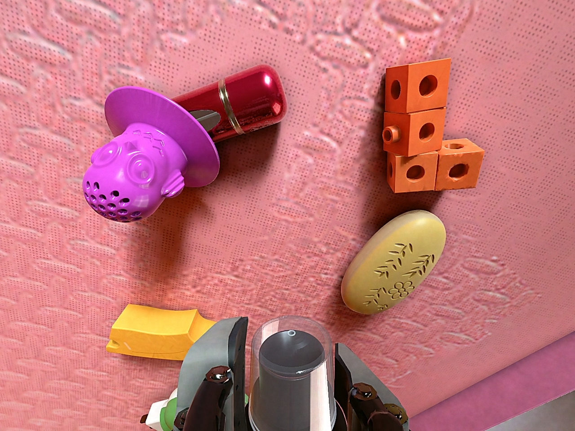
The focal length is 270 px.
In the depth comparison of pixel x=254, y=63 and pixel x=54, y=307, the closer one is pixel x=254, y=63.
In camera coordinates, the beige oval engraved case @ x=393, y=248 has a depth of 0.150m.
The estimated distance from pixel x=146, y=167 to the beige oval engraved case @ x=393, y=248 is 0.129m.
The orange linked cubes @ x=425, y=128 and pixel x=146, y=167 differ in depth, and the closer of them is pixel x=146, y=167.
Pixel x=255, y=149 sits 0.150m from the camera.
